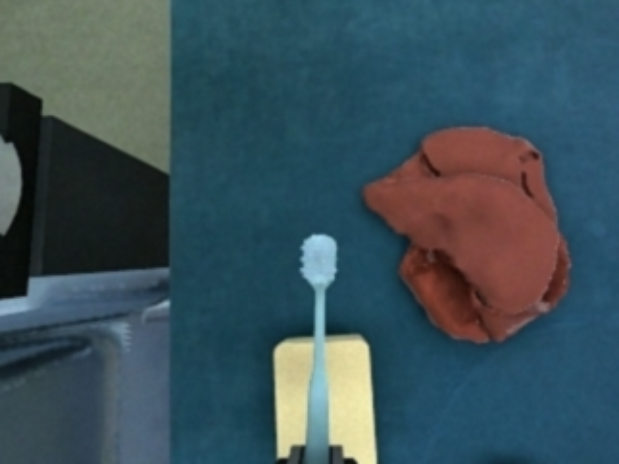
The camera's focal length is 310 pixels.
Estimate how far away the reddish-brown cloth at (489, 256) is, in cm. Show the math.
True size: about 16.4 cm
Opposite edges: (432, 134), (522, 325)
Size in pixels = sqrt((522 - 432)^2 + (325 - 134)^2) = 211 px
Distance = focal length * true size / size in pixels = 310 * 16.4 / 211 = 24.1 cm
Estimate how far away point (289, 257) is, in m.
0.26
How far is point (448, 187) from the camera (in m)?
0.24
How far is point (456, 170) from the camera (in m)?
0.25
